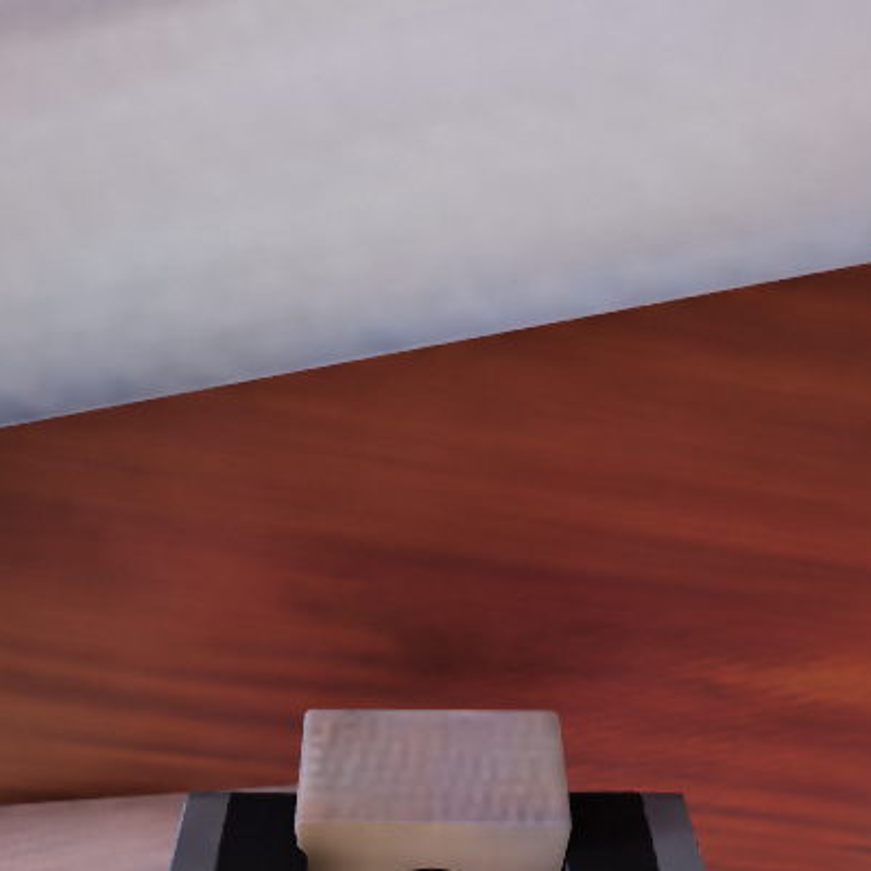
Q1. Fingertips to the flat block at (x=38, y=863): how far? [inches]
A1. 2.8

